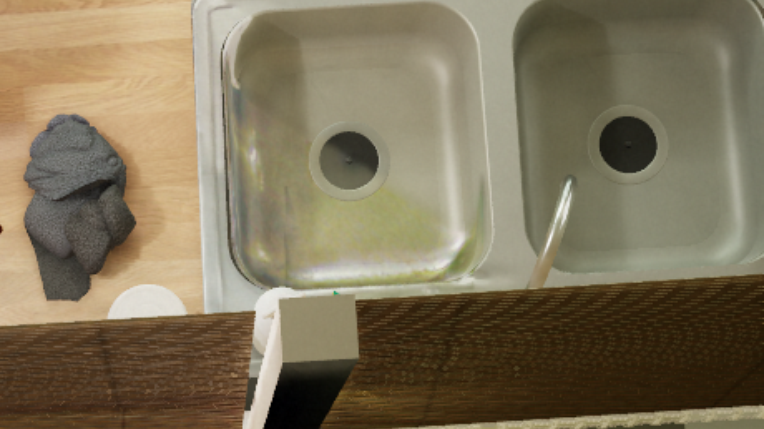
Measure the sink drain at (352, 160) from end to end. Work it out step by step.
Real span ≈ 8.4 cm
Edge pixels: (318, 160), (378, 160)
Span in pixels = 378 − 318 = 60 px
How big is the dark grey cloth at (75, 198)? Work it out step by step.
Real span ≈ 23.7 cm
Edge pixels: (60, 114), (91, 285)
Span in pixels = √((91 − 60)² + (285 − 114)²) = 174 px
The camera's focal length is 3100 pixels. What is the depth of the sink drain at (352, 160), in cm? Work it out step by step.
Distance = focal length × real span / span in pixels = 3100 × 8.4 / 60 = 434.0 cm
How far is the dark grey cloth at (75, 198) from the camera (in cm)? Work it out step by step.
Distance = focal length × real span / span in pixels = 3100 × 23.7 / 174 = 422.2 cm
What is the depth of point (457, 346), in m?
3.254
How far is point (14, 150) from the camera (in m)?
4.221
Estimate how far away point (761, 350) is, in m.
3.428
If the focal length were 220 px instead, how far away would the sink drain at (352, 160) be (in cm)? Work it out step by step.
Distance = focal length × real span / span in pixels = 220 × 8.4 / 60 = 30.8 cm
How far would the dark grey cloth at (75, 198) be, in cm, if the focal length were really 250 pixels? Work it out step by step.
Distance = focal length × real span / span in pixels = 250 × 23.7 / 174 = 34.1 cm
